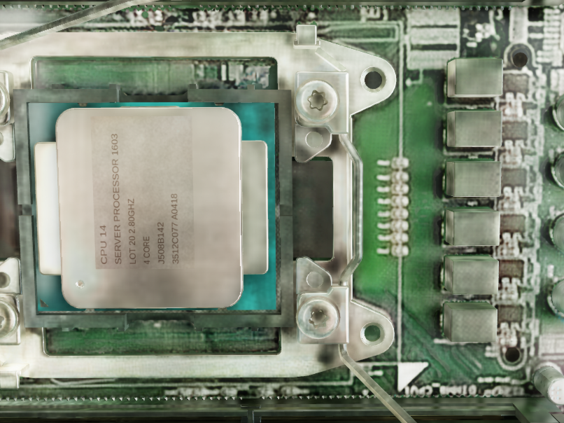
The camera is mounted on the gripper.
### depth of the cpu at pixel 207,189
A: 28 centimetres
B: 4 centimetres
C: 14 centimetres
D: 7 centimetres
C

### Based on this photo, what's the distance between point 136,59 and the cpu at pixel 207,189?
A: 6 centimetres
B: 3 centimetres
B

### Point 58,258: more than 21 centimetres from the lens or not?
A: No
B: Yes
A

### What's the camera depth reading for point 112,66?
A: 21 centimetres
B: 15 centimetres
B

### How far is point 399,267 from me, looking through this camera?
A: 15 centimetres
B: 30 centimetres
A

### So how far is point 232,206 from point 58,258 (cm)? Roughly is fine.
4 centimetres

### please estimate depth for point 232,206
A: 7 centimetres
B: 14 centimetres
B

